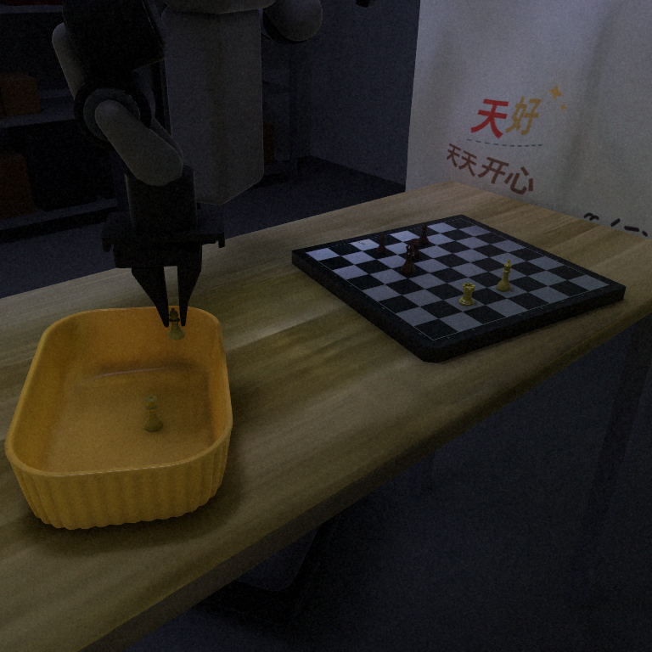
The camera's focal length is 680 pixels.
Q: The point at (375, 510) nearer to the lens than the yellow plastic container near (87, 469)?
A: No.
Q: The point at (334, 589) and the yellow plastic container near (87, 469): distance? Report lengths in meters.
A: About 0.930 metres, straight-line.
Q: What's the z-distance of the point at (334, 589) from the camera? Report lengths in meters.
A: The point at (334, 589) sits about 1.377 metres away.
Q: For this image, is the camera closer to the point at (336, 237) or not, when compared with the point at (58, 508)?
A: No.
Q: depth of the point at (609, 610)
Report lengths in meters.
A: Close to 1.344 metres.
Q: Is the point at (649, 261) nearer to the camera than the point at (39, 513), or the other way round?
A: Should be the point at (39, 513).
Q: Measure how far the point at (58, 508) and the point at (649, 261) are from each other. Report lengths in meters.
A: I get 0.884 metres.
